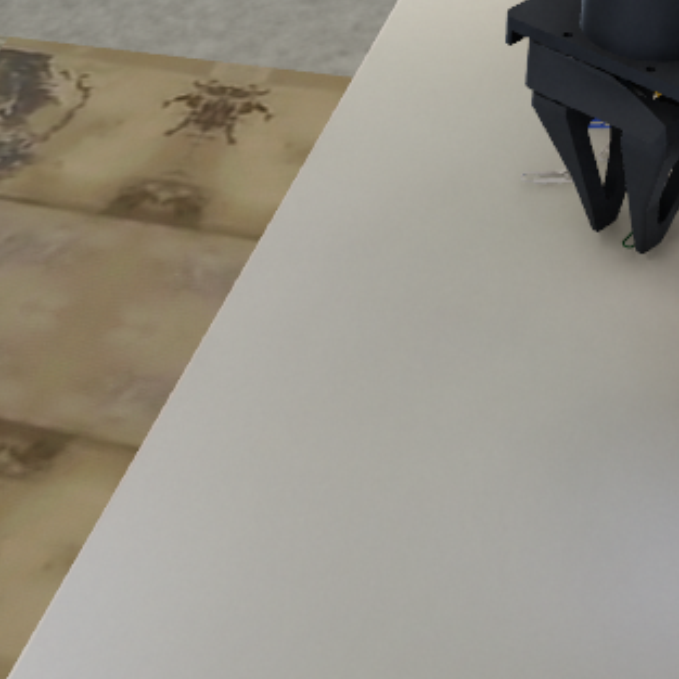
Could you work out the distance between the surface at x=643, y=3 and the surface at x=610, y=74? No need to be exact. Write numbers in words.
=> Four centimetres
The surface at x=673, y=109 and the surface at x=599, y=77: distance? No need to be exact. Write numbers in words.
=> Three centimetres
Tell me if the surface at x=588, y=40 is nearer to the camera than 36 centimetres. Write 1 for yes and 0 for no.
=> 0
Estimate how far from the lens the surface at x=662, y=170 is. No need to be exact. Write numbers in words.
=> Seventy-three centimetres
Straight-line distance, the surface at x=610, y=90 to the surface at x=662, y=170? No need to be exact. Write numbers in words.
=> Four centimetres
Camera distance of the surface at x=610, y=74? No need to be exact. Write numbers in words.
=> Seventy-three centimetres
